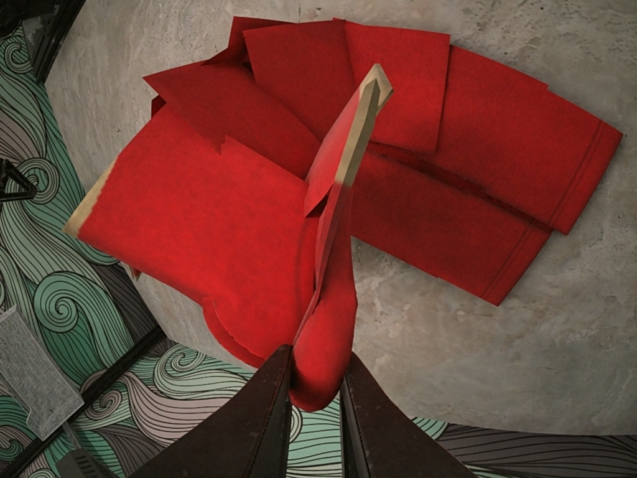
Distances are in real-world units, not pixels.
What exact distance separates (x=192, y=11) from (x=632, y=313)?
1.571 feet

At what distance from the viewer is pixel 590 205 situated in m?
0.173

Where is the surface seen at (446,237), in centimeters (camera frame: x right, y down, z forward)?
(9.7, -0.1, 23.9)

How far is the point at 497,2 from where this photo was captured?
0.143 meters

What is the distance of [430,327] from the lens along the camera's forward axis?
30.6cm

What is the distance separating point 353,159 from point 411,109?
16.3 cm

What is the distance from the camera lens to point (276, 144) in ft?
0.507

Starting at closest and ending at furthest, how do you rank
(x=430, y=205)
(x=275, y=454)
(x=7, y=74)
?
(x=275, y=454), (x=430, y=205), (x=7, y=74)

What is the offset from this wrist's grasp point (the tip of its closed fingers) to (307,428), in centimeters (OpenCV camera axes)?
(-1.7, 26.8, 37.6)

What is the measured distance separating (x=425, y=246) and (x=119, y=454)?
0.682 m

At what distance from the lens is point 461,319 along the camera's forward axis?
0.282 m

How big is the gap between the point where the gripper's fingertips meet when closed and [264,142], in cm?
10.0

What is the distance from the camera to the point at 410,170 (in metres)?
0.226

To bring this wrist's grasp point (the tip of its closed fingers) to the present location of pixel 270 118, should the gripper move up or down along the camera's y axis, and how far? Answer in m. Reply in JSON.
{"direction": "up", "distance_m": 0.101}

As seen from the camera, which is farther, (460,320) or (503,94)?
(460,320)

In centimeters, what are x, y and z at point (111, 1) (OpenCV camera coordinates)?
(-26.3, -30.2, 28.5)

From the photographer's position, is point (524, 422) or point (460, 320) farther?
point (524, 422)

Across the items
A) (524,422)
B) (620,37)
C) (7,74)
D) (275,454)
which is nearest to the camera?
(275,454)

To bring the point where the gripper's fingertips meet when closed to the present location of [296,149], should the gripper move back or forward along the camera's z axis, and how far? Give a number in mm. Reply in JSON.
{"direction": "forward", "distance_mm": 67}

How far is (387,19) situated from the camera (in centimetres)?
18.4

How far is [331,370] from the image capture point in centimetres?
7.5

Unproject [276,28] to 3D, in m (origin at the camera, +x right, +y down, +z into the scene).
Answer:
(-0.025, -0.124, 0.167)

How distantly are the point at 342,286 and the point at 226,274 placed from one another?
44mm

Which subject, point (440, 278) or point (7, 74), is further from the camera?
point (7, 74)

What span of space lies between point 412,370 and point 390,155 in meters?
0.252

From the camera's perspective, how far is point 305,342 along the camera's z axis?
0.262ft

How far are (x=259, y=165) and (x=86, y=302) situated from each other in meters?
0.788
